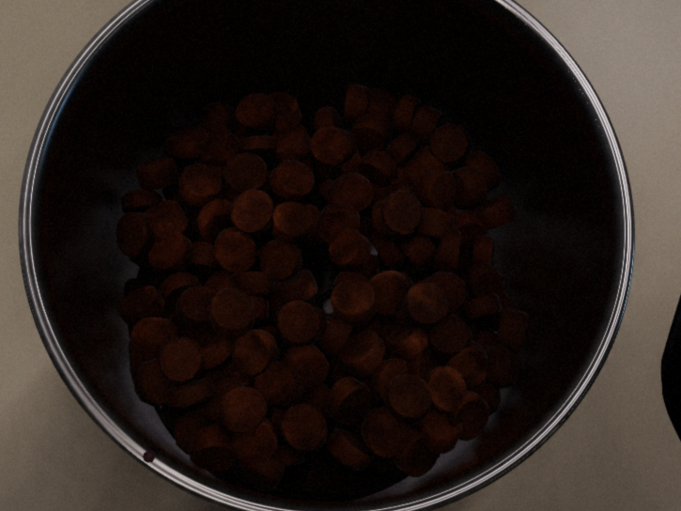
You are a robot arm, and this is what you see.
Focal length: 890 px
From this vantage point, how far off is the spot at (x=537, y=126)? About 14.2 centimeters.
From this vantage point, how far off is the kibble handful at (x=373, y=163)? About 15.7 centimeters.
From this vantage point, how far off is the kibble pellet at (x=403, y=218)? About 15.1 centimeters.
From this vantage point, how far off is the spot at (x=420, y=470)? About 14.4 centimeters.
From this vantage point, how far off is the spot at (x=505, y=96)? About 14.5 centimeters.
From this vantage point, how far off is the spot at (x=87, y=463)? About 18.4 centimeters.
